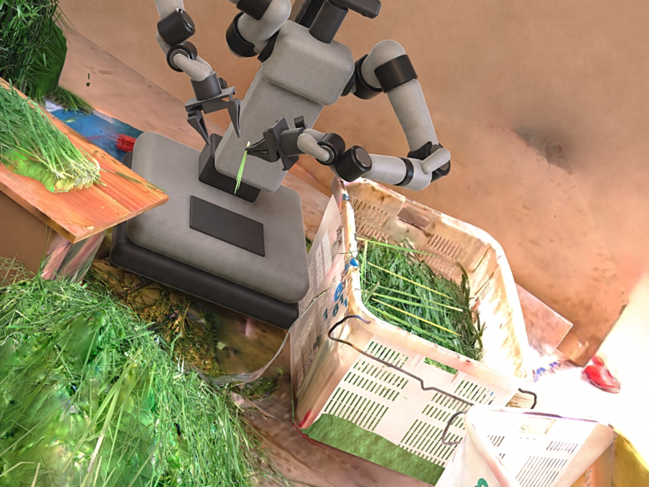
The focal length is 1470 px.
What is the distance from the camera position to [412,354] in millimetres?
3252

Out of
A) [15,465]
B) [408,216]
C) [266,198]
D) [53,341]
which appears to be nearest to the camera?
[15,465]

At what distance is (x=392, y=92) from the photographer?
11.111 feet

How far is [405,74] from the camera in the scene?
132.81 inches

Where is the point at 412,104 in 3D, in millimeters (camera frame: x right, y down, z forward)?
(201, -317, 3372)

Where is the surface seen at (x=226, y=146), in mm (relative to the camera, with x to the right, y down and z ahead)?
(-236, -234, 3540)

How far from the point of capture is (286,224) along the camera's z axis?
3745mm

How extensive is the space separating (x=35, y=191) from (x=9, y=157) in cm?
10.3

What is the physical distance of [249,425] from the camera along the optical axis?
3.269m

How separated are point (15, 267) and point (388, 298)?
932 mm

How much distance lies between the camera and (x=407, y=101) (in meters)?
3.373

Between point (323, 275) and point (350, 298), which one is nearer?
point (350, 298)

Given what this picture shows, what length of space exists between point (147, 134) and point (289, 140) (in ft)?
2.415

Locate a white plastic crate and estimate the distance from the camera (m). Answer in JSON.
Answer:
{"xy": [324, 330], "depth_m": 3.392}

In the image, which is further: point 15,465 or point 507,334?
point 507,334

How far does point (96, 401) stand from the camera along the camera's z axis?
274.1 cm

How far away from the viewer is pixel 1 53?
353.1cm

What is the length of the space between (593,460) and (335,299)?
0.693m
